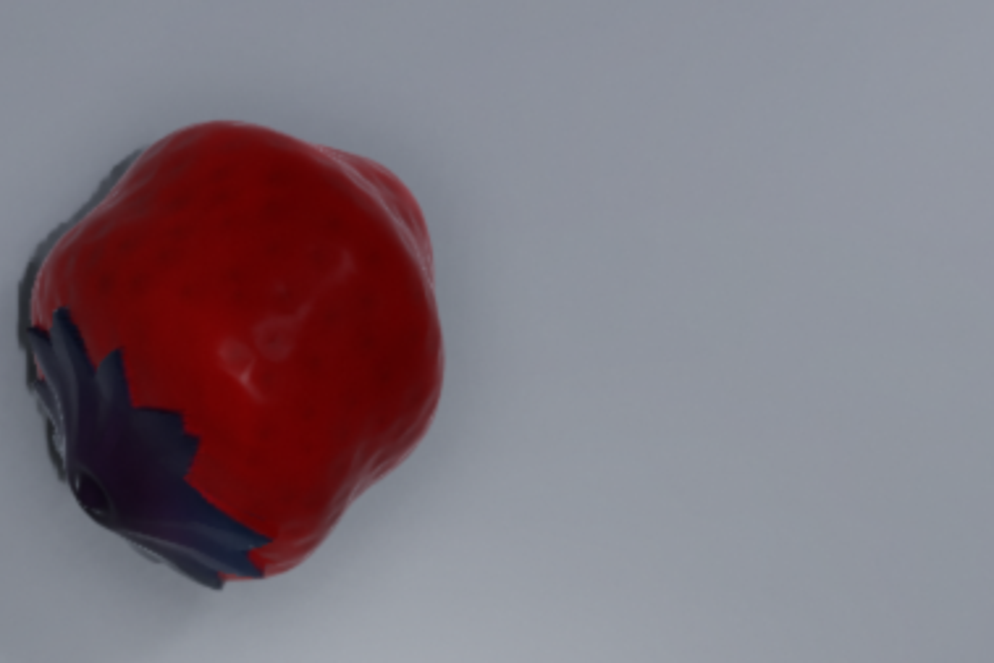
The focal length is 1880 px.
**Please report the distance between the lens and the small red fruit at column 195, row 383. In centimetres, please. Answer in a sentence.**
It's 16.8 cm away.

**Is the small red fruit at column 195, row 383 more than 3 cm in width? True or false?**
True

